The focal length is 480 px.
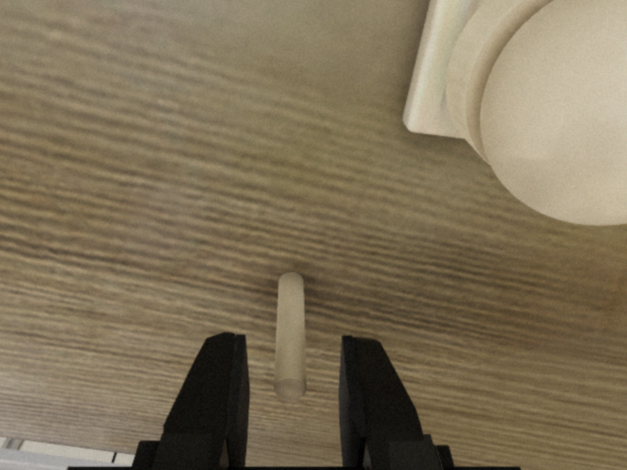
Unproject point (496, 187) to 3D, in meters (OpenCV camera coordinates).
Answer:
(0.058, -0.015, 0.155)

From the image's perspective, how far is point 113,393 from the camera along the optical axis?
0.197m

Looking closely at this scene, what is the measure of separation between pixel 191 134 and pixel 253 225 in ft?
0.115

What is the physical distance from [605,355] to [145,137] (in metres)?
0.193

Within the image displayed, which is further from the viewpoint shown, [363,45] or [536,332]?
[536,332]

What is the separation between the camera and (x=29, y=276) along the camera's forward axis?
166 millimetres

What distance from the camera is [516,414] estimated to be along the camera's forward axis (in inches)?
8.33

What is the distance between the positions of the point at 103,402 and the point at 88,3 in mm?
157

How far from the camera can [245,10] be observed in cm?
12.7

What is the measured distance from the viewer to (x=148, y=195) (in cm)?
15.2

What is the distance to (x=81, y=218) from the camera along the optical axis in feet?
0.509

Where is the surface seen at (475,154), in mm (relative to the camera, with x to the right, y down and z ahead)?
(49, -24, 149)

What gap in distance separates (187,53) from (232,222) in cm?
5.3

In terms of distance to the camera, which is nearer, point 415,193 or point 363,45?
point 363,45

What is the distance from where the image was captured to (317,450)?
0.221 meters

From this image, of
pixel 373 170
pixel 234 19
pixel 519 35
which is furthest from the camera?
pixel 373 170

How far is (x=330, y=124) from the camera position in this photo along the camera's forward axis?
14.3cm

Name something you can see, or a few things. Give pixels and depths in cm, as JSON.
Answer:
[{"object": "small thin wooden dowel", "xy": [286, 343], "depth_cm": 13.7}]
